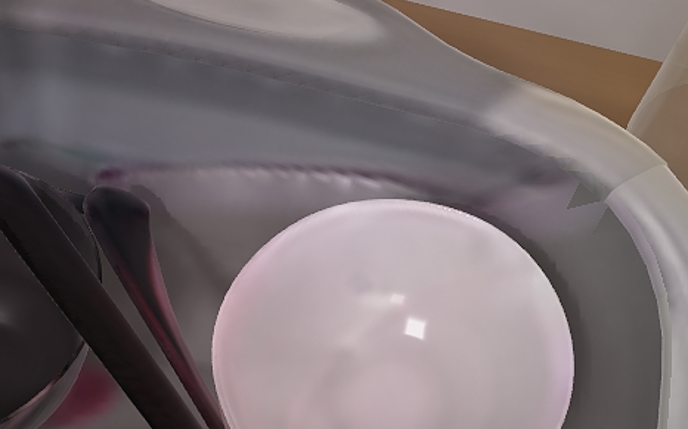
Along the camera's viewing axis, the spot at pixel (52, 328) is 13.5 inches out.
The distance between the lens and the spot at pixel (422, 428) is 11.3 inches.
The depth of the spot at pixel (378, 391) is 11.6 inches.
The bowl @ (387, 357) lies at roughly 11.8 inches from the camera.
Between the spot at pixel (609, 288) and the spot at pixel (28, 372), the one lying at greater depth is the spot at pixel (28, 372).
